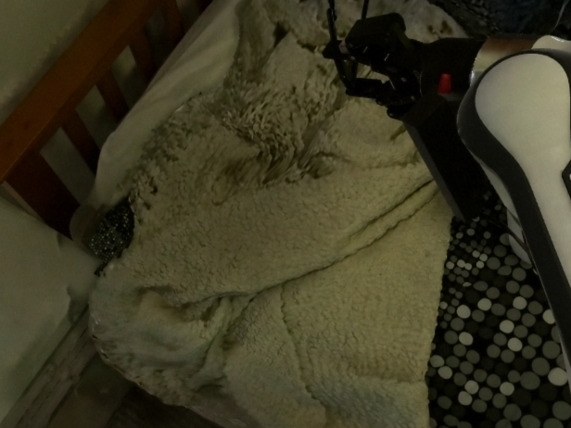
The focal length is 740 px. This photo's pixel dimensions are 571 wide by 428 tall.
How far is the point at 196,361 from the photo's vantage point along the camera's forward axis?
1278 millimetres

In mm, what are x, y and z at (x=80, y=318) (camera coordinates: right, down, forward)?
(-357, 181, 1326)

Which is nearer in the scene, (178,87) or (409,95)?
(409,95)

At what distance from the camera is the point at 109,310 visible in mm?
1265

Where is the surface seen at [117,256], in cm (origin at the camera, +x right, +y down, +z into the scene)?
(-27.8, 6.9, 125.0)

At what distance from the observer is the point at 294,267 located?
1189 millimetres

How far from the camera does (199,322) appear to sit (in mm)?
1211

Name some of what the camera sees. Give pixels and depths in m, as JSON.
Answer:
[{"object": "cream blanket", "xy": [282, 197], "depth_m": 1.183}]

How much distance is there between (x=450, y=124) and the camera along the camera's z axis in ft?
1.975

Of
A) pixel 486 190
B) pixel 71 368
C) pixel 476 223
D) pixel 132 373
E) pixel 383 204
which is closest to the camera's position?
pixel 486 190

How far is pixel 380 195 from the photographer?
45.78 inches

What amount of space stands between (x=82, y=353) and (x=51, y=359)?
11.6cm

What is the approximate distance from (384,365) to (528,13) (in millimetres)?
662

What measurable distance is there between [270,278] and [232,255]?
71mm

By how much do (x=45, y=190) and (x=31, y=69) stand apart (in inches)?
9.27

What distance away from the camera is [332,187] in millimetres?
1164

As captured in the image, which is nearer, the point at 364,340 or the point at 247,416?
the point at 364,340

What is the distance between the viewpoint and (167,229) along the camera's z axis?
1224mm
